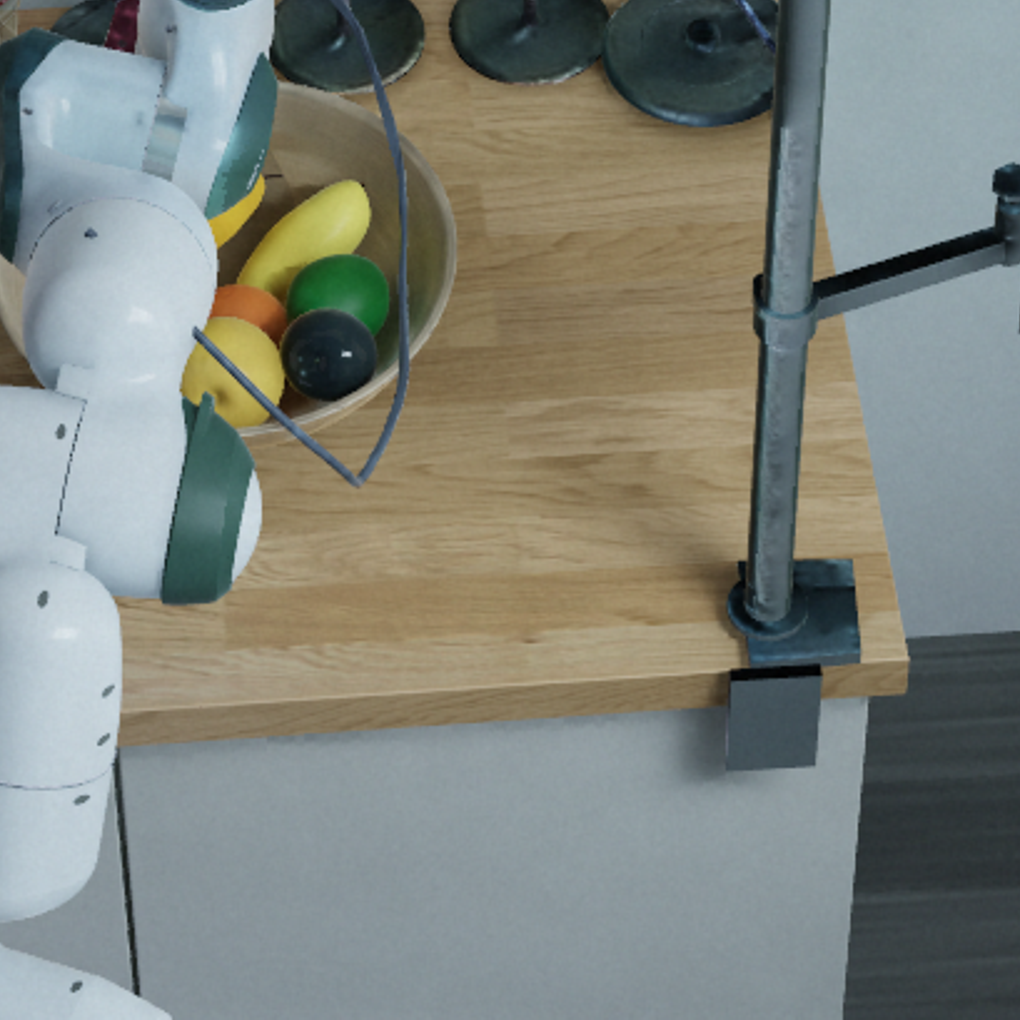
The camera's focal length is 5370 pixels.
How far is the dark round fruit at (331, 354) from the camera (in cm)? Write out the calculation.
Real size ≈ 6.5 cm
Endpoints: (279, 354), (376, 354)
Size in the image = 376 - 279 = 97 px
Distance from the camera = focal length × real size / size in the image = 5370 × 6.5 / 97 = 359.8 cm
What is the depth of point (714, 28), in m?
3.886
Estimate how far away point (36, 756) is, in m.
3.006
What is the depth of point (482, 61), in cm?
390.8
